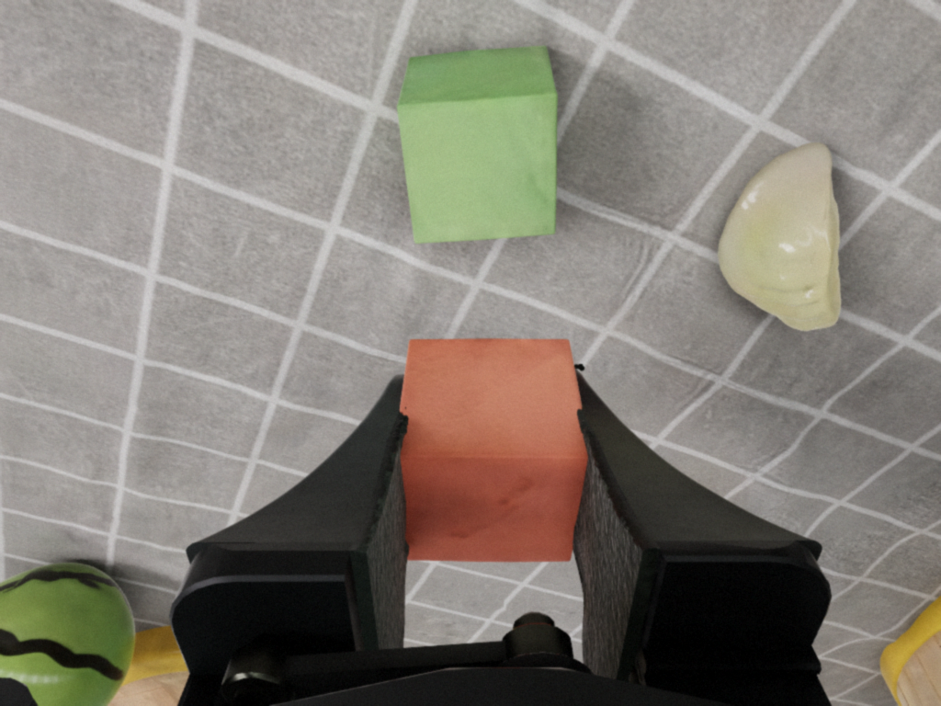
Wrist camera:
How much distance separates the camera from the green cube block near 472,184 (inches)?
6
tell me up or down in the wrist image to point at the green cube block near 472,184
up
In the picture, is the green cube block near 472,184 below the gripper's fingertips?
no
